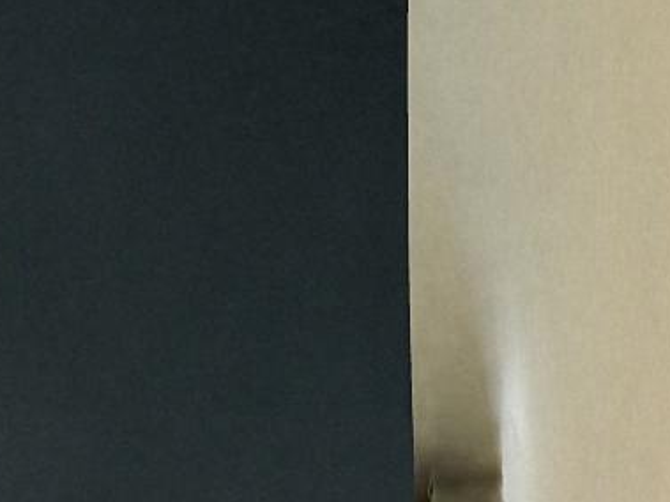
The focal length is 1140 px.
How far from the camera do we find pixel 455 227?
12.8cm

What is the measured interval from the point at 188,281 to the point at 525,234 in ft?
0.42

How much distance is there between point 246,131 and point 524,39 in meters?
0.12

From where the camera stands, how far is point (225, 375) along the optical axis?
26.2cm

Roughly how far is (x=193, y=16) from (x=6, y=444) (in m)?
0.11

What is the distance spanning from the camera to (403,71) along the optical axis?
263 millimetres

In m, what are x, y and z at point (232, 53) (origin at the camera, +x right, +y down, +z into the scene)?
(-0.023, -0.045, 0.266)

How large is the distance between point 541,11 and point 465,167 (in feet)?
0.12

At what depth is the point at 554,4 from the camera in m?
0.16

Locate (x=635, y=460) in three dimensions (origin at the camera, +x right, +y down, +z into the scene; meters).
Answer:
(0.052, 0.036, 0.192)

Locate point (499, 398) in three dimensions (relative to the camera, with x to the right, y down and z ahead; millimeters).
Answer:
(19, 17, 128)

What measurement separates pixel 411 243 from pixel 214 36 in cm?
16.0

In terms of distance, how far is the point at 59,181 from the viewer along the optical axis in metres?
0.27

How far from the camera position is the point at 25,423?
10.41 inches

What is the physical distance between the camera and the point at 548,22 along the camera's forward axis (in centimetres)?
16.0

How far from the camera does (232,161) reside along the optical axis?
0.27 metres

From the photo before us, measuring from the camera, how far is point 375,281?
261 millimetres
